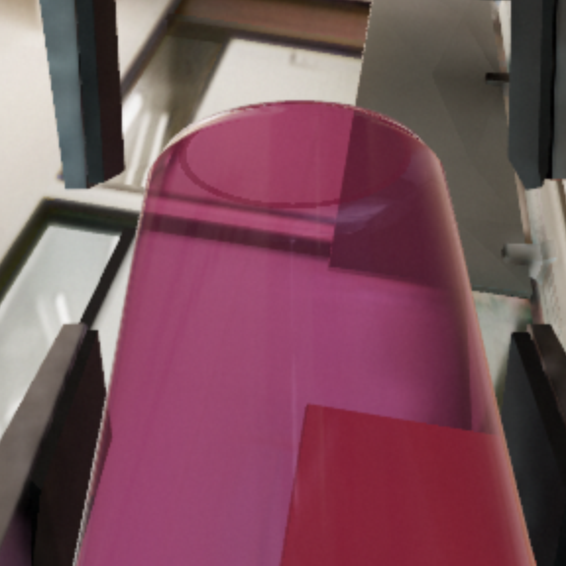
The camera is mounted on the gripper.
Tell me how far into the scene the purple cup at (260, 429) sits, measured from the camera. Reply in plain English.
From the viewpoint of this photo, the purple cup at (260, 429) is 12.9 centimetres away.
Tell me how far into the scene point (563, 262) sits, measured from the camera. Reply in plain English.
From the viewpoint of this photo, point (563, 262) is 139.8 centimetres away.
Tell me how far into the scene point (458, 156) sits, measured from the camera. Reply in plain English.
From the viewpoint of this photo, point (458, 156) is 169.6 centimetres away.
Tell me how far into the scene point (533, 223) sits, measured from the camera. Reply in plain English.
From the viewpoint of this photo, point (533, 223) is 157.1 centimetres away.
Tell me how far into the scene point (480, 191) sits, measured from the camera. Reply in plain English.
From the viewpoint of this photo, point (480, 191) is 160.0 centimetres away.
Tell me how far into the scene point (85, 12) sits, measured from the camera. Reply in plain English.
From the viewpoint of this photo, point (85, 12) is 16.5 centimetres away.
